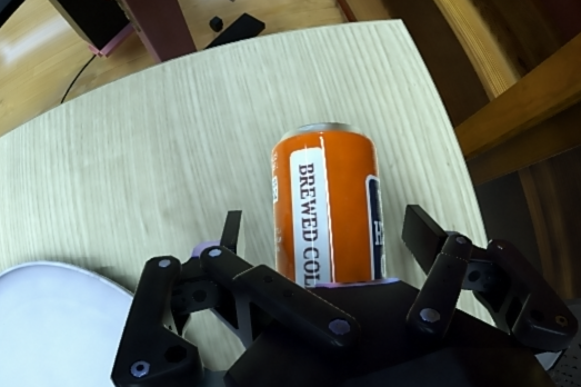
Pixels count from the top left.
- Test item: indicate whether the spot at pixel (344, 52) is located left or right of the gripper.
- right
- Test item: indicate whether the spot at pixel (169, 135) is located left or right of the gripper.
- left
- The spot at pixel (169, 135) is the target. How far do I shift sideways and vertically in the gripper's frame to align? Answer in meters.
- 0.095 m to the left, 0.036 m up
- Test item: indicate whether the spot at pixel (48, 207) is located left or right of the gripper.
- left
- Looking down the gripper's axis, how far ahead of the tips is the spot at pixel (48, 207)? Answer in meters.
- around 0.032 m
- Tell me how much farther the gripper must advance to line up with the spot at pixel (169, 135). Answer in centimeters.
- around 5.4 cm
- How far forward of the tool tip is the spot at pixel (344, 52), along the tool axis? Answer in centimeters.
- around 8.5 cm
